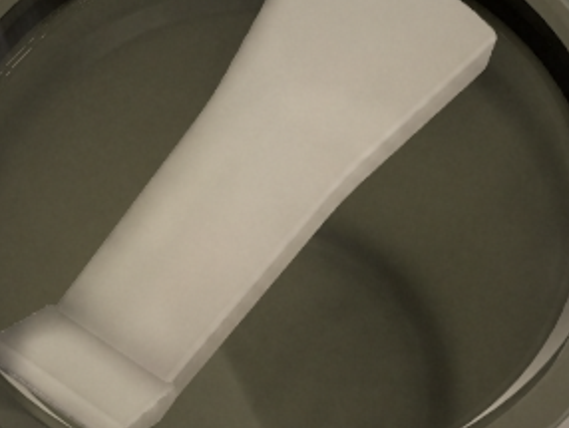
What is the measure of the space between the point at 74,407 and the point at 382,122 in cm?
5.0

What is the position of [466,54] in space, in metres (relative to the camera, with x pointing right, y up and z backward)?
(0.023, 0.020, -0.110)

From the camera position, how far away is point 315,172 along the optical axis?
10.1cm

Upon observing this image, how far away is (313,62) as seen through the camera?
10.9 cm

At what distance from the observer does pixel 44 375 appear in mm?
82

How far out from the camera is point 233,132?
0.339 ft

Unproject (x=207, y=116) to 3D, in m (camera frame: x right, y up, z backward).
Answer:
(-0.009, 0.012, -0.104)

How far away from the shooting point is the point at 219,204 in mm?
98

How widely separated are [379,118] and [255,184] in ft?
0.058

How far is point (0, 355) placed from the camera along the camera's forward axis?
0.273 feet

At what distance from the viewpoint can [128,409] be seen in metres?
0.083

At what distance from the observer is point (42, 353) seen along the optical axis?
0.085 m

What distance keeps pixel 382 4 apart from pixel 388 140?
20 mm

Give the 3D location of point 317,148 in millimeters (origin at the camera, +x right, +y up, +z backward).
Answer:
(4, 8, -102)

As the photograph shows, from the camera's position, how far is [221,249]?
9.6 centimetres
